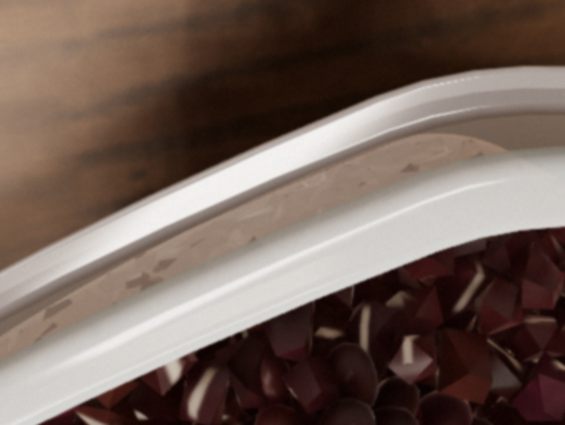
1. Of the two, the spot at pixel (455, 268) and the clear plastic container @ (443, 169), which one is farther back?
spot at pixel (455, 268)
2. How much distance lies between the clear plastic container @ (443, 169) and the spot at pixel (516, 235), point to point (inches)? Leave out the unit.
2.1
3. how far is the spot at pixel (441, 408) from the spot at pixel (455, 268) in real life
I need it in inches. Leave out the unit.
0.7
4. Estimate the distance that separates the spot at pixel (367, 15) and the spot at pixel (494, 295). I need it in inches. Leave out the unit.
1.9
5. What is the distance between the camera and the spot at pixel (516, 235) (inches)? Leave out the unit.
5.0
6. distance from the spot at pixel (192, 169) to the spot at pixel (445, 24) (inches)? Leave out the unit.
1.7
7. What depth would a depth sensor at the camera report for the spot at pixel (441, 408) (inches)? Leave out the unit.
5.1
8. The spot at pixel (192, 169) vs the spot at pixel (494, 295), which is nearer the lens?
spot at pixel (494, 295)
